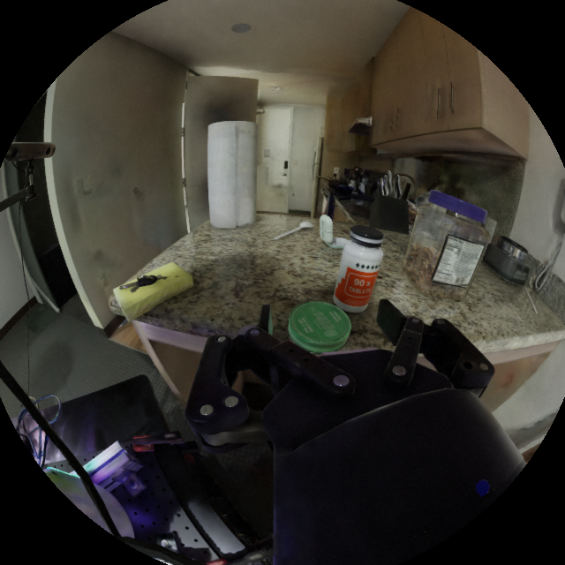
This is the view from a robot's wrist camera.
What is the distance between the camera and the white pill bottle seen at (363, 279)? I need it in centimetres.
About 23.5 centimetres.
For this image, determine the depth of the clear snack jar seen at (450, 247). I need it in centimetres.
24.8 centimetres.
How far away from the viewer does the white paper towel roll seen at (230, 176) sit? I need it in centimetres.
45.7 centimetres or so.
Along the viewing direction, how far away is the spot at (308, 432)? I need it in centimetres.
About 5.6 centimetres.
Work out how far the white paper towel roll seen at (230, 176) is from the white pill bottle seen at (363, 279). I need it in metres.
Just about 0.404 metres.
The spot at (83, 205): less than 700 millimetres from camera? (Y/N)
N
